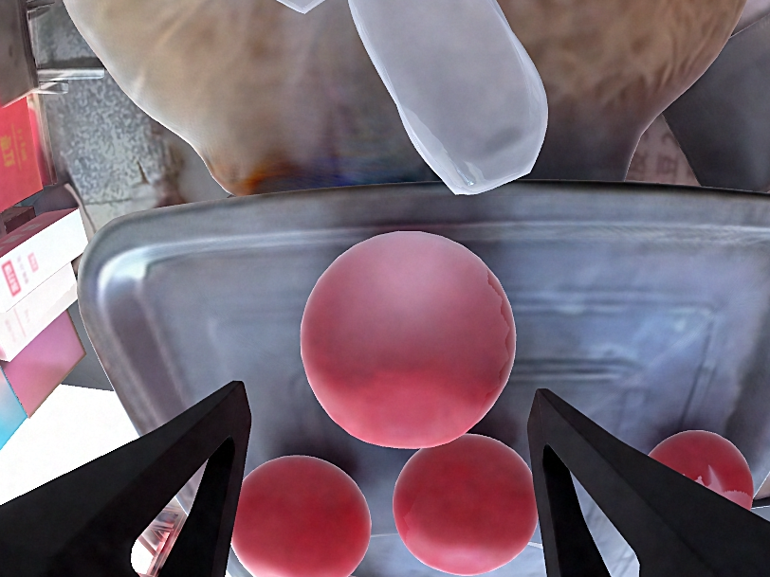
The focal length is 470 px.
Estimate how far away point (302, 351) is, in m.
0.116
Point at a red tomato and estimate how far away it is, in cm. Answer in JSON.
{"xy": [467, 517], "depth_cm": 14.5}
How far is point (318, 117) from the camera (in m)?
0.148
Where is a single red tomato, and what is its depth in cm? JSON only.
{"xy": [403, 334], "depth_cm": 9.9}
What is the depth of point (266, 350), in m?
0.171
